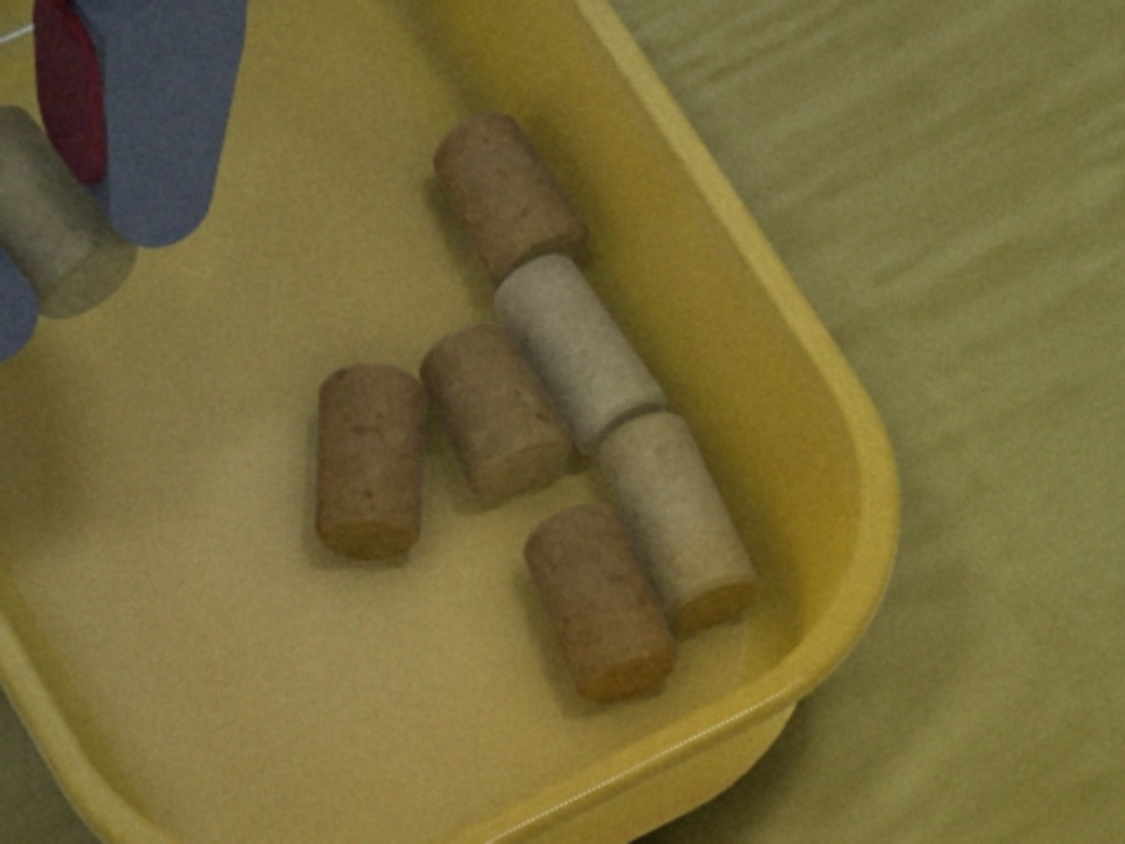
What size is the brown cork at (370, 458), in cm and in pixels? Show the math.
Physical span ≈ 3.8 cm
Edges: (367, 560), (373, 363)
Span in pixels = √((373 - 367)² + (560 - 363)²) = 197 px
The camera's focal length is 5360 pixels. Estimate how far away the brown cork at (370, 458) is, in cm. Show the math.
Distance from the camera = focal length × physical span / span in pixels = 5360 × 3.8 / 197 = 103.4 cm
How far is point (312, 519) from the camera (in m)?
1.053
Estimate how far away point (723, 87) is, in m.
1.109
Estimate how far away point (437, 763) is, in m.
1.030
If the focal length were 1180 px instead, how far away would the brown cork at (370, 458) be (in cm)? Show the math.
Distance from the camera = focal length × physical span / span in pixels = 1180 × 3.8 / 197 = 22.8 cm
